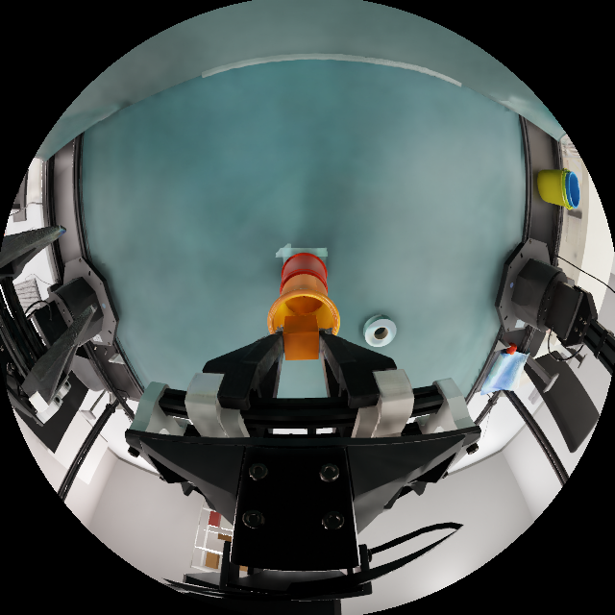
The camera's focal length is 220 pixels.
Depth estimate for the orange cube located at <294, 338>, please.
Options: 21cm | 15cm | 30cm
15cm
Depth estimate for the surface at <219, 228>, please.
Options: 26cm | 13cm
26cm
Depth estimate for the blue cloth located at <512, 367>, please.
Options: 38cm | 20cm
38cm
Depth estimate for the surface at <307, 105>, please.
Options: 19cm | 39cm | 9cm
19cm
